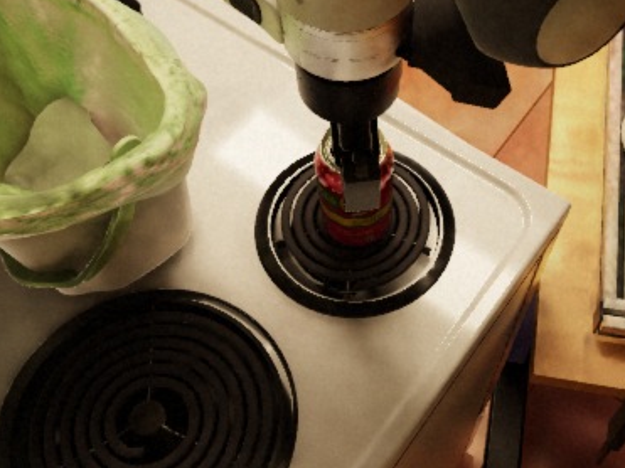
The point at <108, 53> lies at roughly 0.678m from the camera.
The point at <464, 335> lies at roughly 0.702m from the camera.
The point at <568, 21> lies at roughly 0.387m from the camera.
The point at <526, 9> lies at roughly 0.385m from the camera.
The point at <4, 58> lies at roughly 0.755m from the camera.
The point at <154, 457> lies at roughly 0.701m from the camera.
